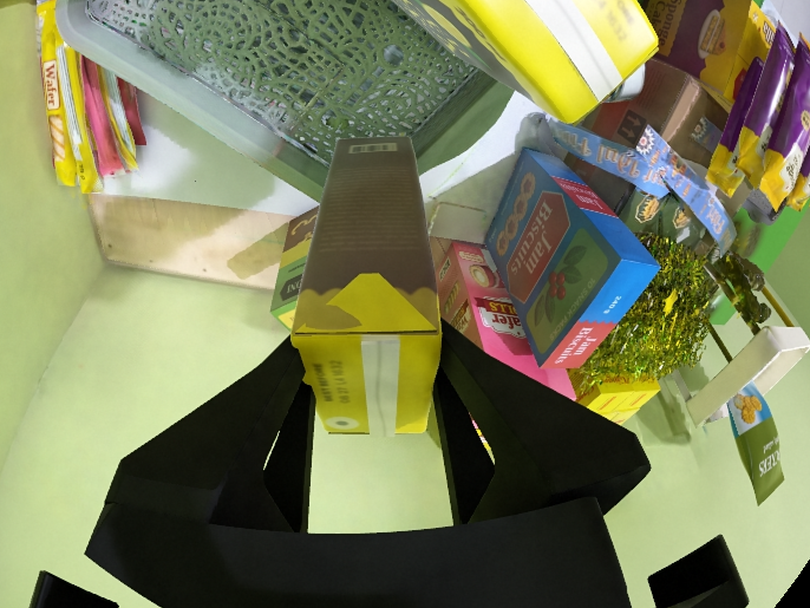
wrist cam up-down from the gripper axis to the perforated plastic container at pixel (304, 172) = 1.9 centimeters up
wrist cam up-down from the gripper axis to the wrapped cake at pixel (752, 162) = 6.4 centimeters up
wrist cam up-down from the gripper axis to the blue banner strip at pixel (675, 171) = 2.5 centimeters up
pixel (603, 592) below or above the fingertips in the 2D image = below
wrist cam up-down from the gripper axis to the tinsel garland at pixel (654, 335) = 14.0 centimeters down
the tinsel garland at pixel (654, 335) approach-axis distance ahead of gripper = 12.7 centimeters
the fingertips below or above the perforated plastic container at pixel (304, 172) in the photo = below
